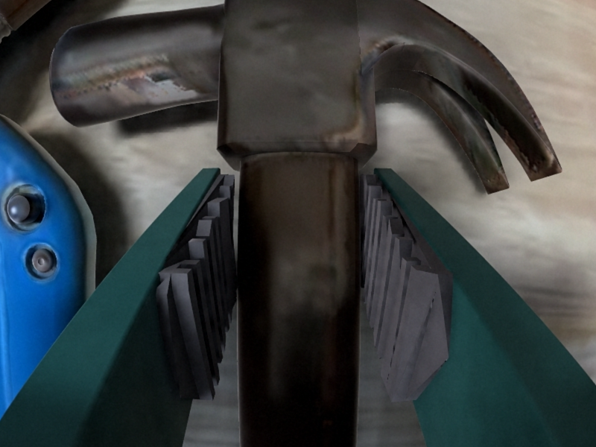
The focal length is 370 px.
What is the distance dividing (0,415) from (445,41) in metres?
0.149

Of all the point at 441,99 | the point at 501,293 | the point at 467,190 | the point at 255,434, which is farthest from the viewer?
the point at 467,190

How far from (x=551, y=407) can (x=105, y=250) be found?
11.6 centimetres

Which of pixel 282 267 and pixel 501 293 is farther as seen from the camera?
pixel 282 267

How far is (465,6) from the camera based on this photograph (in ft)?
0.384

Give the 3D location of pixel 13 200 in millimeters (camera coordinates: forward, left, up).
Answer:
(69, 66, 6)

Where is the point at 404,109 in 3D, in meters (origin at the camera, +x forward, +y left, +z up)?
(0.112, -0.034, 0.036)

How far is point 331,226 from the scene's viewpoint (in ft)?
0.238

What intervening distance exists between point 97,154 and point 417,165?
103mm

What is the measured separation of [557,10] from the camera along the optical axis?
0.393 ft

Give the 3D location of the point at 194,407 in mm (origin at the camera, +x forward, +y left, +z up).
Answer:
(102, 32, -57)

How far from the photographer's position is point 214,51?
7.4cm

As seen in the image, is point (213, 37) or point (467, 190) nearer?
point (213, 37)

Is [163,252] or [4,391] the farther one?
[4,391]

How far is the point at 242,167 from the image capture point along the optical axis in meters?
0.078

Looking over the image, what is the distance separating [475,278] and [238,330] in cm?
5.2

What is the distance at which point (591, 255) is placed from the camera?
0.110 metres

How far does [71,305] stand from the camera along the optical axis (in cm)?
7.9

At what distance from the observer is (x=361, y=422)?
0.339 ft

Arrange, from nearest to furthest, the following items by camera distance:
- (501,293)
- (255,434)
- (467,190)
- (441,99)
(501,293) → (255,434) → (441,99) → (467,190)

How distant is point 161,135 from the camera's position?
0.357 feet

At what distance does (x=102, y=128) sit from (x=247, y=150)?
67 mm

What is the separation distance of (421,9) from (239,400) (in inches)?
3.86
